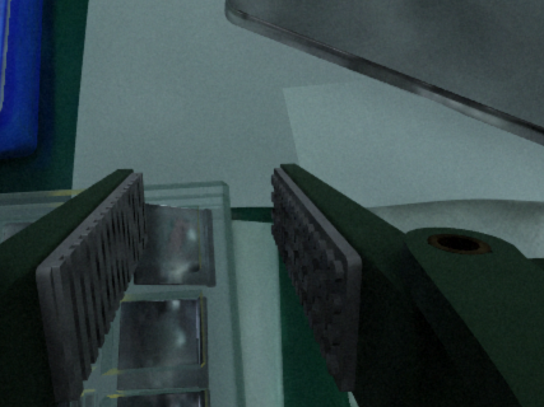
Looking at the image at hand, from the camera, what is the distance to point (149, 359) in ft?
0.40

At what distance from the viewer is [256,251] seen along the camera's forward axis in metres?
0.17

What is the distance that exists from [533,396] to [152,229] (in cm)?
11.3

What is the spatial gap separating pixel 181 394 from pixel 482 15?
22.2cm

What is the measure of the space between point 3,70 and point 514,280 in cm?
16.7

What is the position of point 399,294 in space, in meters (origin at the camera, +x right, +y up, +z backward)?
(0.013, -0.010, -0.045)

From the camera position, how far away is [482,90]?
19.8 centimetres

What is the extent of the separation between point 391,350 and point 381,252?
1.3 centimetres

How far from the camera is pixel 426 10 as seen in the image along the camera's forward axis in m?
0.21

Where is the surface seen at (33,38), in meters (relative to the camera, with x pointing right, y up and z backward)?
(-0.121, 0.083, -0.185)

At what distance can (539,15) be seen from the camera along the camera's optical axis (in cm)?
21.8

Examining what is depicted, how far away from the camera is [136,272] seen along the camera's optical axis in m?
0.12

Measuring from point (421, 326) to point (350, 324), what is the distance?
0.02 m

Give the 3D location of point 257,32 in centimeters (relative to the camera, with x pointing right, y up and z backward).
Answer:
(-0.9, 8.8, -20.3)

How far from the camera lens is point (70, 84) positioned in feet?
0.63

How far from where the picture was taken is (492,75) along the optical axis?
202mm

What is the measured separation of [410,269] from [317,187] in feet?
0.16

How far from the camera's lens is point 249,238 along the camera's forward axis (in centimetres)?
17.5
